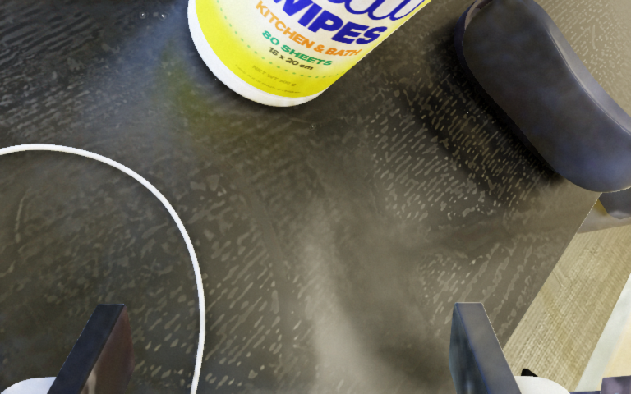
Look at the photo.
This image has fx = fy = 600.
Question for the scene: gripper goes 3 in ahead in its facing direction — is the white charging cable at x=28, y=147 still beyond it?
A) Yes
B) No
A
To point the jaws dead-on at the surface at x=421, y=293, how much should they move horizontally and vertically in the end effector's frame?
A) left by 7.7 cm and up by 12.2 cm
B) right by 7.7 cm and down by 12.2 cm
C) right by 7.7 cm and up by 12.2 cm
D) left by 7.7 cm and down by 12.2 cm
B
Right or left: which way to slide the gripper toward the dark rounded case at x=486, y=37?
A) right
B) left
A
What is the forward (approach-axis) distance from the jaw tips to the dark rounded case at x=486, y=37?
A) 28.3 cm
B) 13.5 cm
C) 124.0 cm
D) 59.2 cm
A
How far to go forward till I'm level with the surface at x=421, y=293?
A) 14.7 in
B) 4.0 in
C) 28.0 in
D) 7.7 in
D
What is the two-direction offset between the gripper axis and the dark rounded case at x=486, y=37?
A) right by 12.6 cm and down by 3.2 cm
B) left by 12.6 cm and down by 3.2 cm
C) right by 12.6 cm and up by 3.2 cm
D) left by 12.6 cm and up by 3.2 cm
C
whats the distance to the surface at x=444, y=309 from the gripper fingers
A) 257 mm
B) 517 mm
A
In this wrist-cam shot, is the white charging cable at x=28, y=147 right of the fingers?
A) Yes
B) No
B
